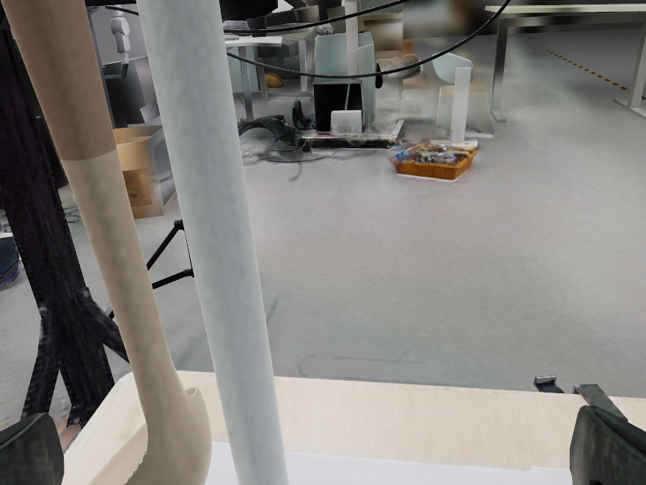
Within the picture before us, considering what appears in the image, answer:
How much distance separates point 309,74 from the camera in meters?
0.939

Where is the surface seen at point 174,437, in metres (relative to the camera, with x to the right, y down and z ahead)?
(-0.055, 0.072, 0.190)

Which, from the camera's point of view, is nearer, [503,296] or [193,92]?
[193,92]

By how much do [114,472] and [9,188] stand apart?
39.23 inches

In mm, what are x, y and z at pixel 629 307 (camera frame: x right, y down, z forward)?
(975, 205, 1641)

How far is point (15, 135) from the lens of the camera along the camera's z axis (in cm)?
99.5

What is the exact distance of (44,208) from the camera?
108.0 cm

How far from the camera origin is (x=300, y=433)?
1.481ft

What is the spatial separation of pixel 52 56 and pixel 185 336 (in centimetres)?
157.9

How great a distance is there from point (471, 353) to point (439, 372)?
0.129 m

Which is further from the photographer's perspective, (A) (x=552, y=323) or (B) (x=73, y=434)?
(A) (x=552, y=323)

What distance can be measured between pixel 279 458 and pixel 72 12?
0.155 metres

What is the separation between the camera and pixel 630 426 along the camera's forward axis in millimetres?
85

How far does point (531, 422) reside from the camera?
17.61 inches

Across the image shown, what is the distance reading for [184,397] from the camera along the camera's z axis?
197mm

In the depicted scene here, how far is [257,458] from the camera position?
179mm

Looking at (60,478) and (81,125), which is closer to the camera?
(60,478)

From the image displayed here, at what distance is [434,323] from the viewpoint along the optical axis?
161.9 cm

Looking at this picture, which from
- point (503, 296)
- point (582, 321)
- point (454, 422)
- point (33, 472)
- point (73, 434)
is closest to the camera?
point (33, 472)

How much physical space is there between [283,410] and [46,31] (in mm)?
409

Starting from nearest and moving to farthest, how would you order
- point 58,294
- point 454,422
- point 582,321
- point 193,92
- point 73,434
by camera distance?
point 193,92 → point 454,422 → point 58,294 → point 73,434 → point 582,321

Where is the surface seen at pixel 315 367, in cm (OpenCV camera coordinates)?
(-2.1, 35.4, 146.4)
